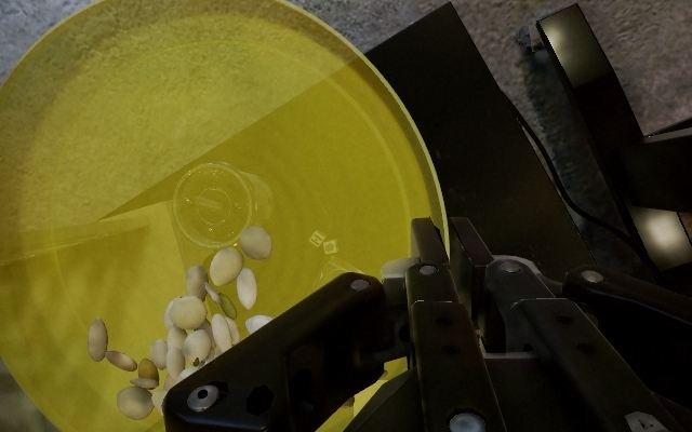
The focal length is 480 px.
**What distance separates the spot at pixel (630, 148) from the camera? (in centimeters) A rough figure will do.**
Looks like 72 centimeters.

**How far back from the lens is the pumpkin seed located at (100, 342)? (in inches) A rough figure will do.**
Its depth is about 8 inches.

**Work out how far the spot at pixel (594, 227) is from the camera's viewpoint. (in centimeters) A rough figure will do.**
About 96 centimeters from the camera.

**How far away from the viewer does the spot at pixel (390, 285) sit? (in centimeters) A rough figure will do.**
About 13 centimeters.

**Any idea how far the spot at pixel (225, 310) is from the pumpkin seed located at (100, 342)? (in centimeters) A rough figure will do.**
Around 6 centimeters, point to point.

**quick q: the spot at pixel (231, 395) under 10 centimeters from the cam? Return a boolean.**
True

